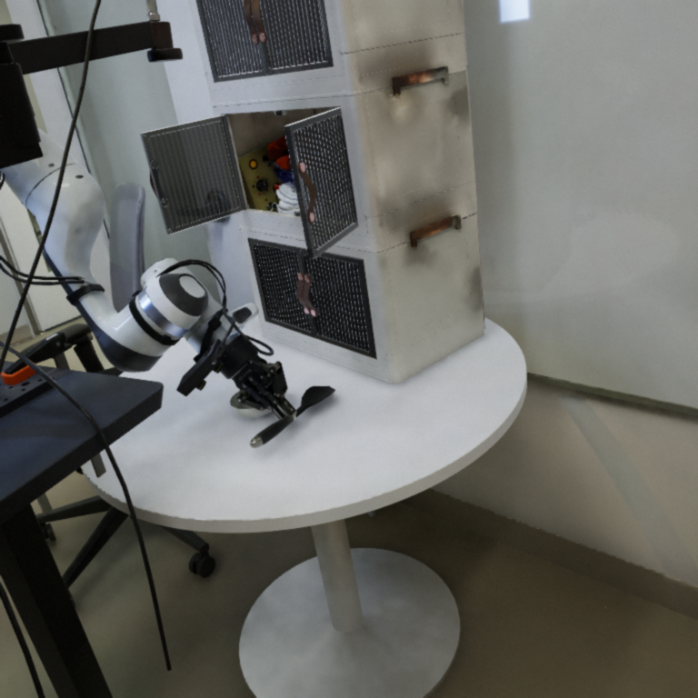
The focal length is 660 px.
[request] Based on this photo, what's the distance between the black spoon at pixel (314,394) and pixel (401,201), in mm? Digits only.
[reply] 392
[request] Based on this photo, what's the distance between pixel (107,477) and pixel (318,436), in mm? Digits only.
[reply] 370
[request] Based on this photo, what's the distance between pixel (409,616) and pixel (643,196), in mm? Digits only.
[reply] 1118
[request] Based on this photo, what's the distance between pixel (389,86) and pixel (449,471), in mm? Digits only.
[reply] 641
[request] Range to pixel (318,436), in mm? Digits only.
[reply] 1162
